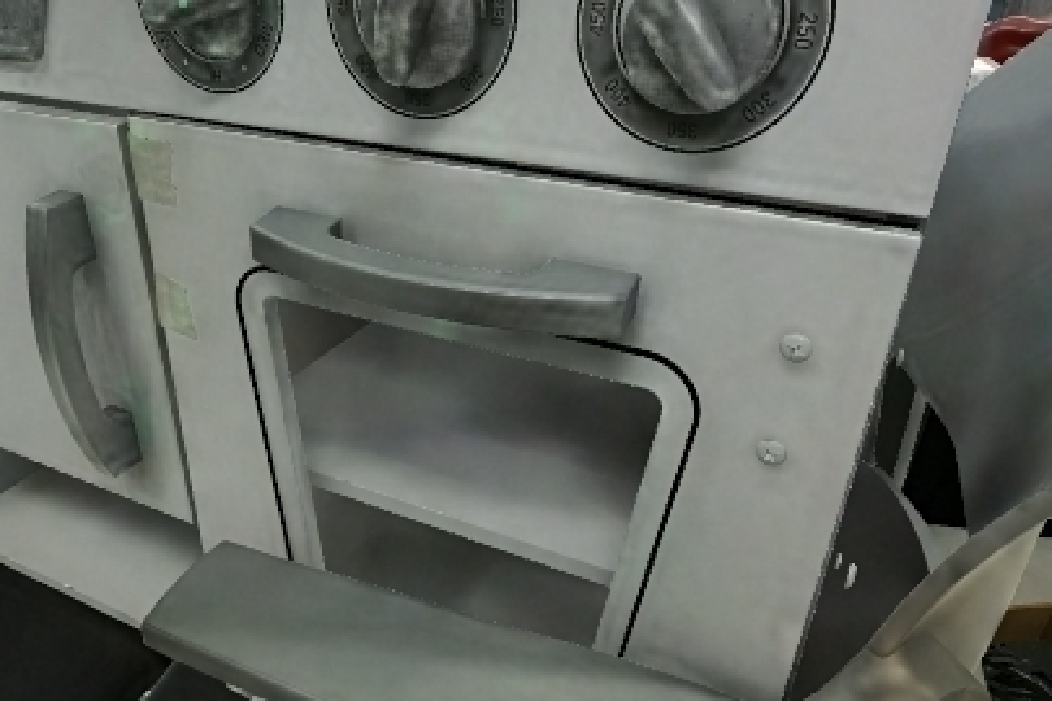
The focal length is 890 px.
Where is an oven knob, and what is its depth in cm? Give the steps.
Location: (723, 48)
Edge pixels: (624, 31), (779, 31)
Span in the image = 779 - 624 = 155 px
Real span ~ 3.4 cm
Distance from the camera = focal length * real span / span in the image = 890 * 3.4 / 155 = 19.5 cm
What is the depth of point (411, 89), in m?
0.251
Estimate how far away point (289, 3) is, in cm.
25.8
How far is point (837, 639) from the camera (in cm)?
56.9
